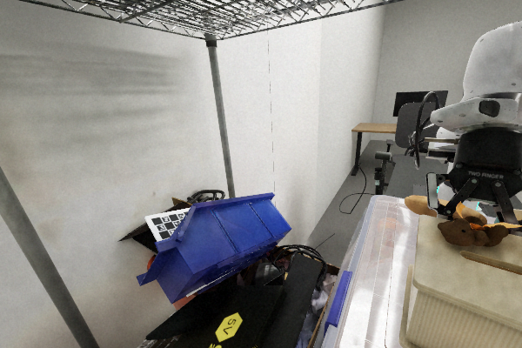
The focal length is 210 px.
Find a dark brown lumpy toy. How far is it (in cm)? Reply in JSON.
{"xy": [467, 226], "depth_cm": 25.0}
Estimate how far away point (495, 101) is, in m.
0.288
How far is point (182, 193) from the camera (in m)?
0.693
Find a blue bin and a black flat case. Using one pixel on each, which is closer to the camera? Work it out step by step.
Blue bin: pixel (242, 233), depth ≈ 45.7 cm
Black flat case: pixel (204, 309), depth ≈ 39.9 cm
Depths: 39.9 < 45.7
Closer to the camera: black flat case
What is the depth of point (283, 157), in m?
1.288
